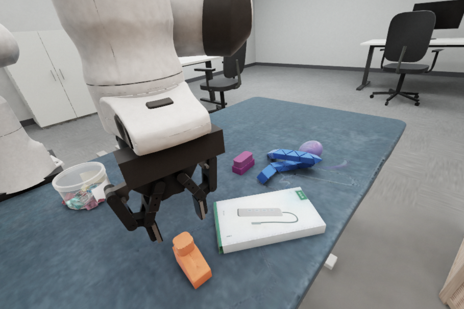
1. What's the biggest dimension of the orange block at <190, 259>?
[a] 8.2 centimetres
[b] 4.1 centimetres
[a] 8.2 centimetres
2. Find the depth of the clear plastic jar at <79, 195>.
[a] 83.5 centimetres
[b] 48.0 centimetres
[b] 48.0 centimetres
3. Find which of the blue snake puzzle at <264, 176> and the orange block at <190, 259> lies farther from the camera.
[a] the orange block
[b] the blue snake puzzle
[b] the blue snake puzzle
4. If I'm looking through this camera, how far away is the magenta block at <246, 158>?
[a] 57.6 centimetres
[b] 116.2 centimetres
[a] 57.6 centimetres
